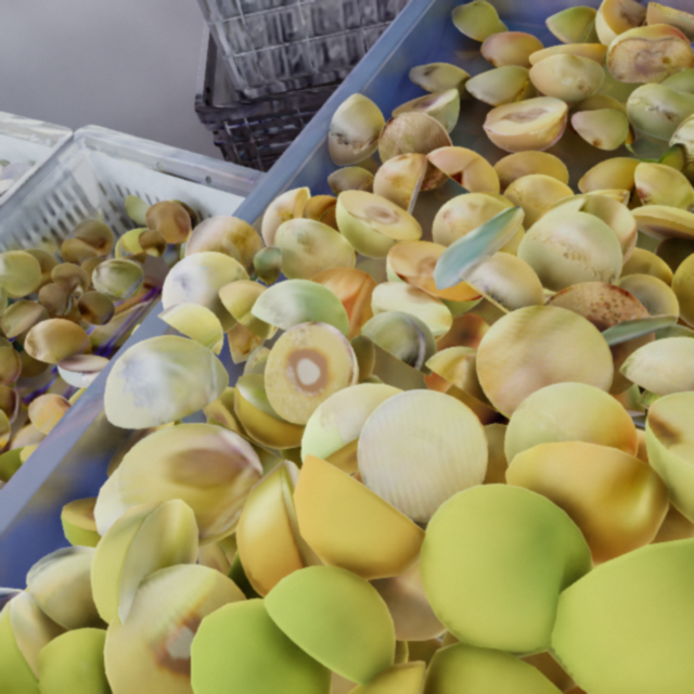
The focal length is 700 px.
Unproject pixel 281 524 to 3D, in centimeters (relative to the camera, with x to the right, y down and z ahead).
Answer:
(-2.4, 6.6, 26.0)

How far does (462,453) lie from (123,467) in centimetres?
16.1

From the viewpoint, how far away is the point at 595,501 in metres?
0.226

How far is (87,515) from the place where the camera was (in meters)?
0.407

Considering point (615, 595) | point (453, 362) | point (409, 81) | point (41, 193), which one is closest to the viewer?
point (615, 595)

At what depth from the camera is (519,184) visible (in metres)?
0.494

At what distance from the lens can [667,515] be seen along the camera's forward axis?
26.2 centimetres

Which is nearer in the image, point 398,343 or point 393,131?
point 398,343

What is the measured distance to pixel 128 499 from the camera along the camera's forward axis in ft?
1.037

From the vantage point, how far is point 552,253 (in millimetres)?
372

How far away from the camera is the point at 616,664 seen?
0.648 feet

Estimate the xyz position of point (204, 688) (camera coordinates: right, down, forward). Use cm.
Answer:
(-4.4, 10.6, 21.8)

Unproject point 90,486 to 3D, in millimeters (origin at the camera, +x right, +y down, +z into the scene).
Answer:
(-163, 88, 445)

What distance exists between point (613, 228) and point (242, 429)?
24.5 centimetres

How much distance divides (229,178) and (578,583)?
0.714m

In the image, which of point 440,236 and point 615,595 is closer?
point 615,595

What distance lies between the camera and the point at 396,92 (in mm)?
640

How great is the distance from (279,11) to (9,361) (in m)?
0.519

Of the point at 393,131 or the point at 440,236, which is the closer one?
the point at 440,236

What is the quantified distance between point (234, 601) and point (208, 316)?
7.05 inches

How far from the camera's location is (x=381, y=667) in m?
0.220

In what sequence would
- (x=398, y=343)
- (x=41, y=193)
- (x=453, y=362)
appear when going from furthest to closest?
1. (x=41, y=193)
2. (x=398, y=343)
3. (x=453, y=362)

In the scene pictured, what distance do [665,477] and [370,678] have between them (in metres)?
0.116
